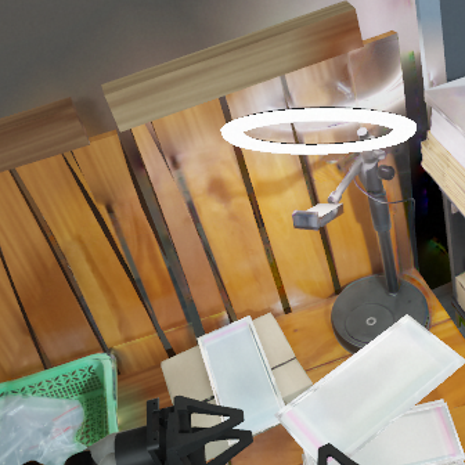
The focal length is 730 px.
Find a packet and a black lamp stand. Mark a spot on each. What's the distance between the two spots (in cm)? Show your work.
Packet: pixel (353, 396), depth ~ 81.5 cm
Black lamp stand: pixel (321, 212), depth ~ 95.6 cm
Offset in the image plane ~ 20.3 cm
Depth offset = 95.6 - 81.5 = 14.1 cm
Distance = sqrt(offset in the image plane**2 + depth offset**2) = sqrt(20.3**2 + 14.1**2) = 24.7 cm
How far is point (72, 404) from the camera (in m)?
1.198
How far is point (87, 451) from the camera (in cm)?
84.2
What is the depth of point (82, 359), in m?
1.226
